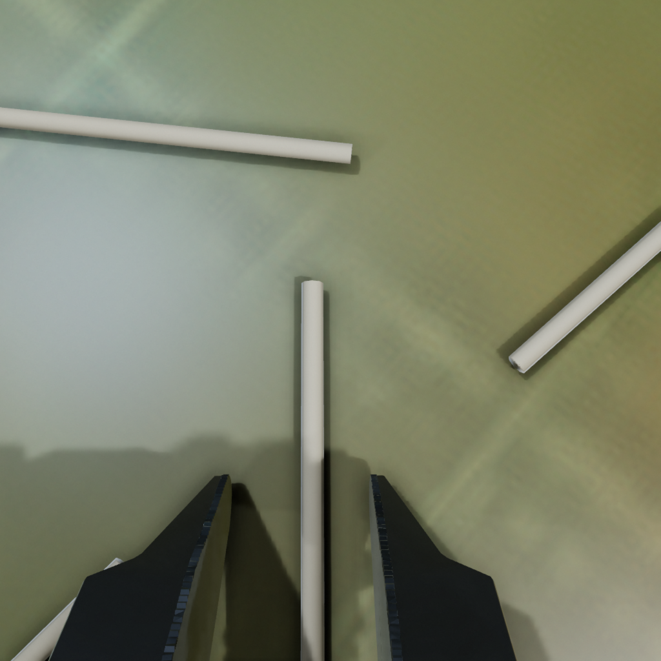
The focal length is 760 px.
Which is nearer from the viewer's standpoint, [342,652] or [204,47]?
[342,652]

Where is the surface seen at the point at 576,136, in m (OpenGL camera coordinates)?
(0.046, 0.036, -0.140)

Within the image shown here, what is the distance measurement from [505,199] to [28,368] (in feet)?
0.30

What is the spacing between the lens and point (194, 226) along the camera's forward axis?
0.14 meters

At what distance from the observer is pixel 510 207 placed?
13.8cm

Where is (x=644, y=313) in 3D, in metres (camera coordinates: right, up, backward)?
(0.056, 0.003, -0.134)

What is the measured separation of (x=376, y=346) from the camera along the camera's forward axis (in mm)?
133

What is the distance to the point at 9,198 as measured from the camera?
0.14 meters

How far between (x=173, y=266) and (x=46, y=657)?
0.07 m

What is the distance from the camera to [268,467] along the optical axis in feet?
0.42

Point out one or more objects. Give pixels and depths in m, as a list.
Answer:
- small stick [309,432]: 0.125 m

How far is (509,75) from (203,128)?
0.06 m

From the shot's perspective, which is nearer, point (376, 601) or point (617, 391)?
point (376, 601)

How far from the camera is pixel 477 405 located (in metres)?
0.13

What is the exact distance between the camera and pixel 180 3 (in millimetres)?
146

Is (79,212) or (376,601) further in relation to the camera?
(79,212)

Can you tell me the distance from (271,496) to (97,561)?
3.1cm

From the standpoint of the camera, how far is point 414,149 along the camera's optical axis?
0.459 feet
